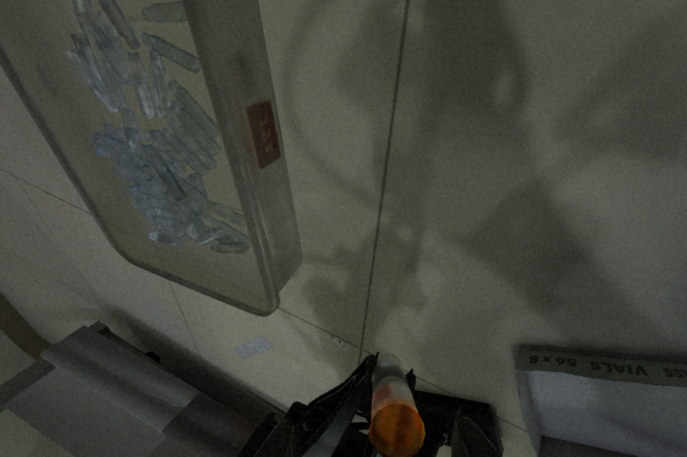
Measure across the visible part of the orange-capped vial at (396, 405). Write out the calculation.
True size ≈ 1.4 cm
Endpoints: (371, 409), (415, 403)
Apparent size = sqrt((415 - 371)^2 + (409 - 403)^2) = 44 px
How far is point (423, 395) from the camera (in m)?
0.457
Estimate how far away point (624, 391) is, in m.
0.311
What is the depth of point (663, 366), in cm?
26.8
